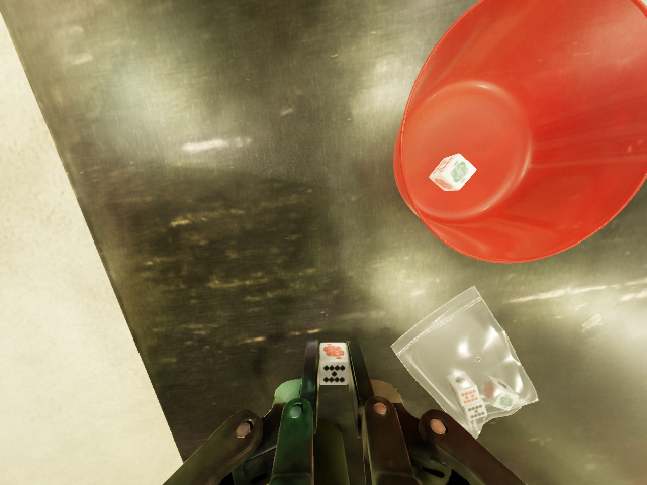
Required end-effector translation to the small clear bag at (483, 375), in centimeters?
To get to the small clear bag at (483, 375): 11.7 centimetres right, 4.1 centimetres down and 2.5 centimetres forward.

